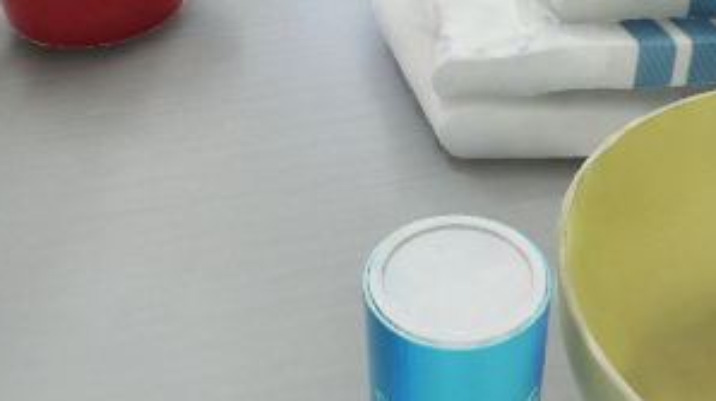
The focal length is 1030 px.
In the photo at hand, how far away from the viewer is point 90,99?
17.11 inches

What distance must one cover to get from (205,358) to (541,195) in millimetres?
135

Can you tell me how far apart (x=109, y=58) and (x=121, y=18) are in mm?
18

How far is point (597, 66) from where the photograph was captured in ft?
1.23

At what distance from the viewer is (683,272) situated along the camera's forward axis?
30.6 cm

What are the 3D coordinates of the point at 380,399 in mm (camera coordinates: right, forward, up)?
(5, 228, -44)

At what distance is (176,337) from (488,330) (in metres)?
0.15

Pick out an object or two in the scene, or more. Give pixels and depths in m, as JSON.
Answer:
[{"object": "folded towel", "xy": [522, 54], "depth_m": 0.371}]

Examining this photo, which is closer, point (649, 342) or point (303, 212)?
point (649, 342)

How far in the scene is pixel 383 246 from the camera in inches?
8.89

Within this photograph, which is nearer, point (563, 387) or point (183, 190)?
point (563, 387)

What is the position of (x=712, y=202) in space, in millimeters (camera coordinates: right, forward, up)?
(108, 304, -1)

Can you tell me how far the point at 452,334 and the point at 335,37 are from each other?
0.28 metres

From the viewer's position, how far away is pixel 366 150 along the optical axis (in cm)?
40.1

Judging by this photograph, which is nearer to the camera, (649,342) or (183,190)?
(649,342)

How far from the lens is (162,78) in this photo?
0.45m

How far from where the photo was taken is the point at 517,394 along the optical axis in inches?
8.61

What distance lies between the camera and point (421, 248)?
22.6 cm
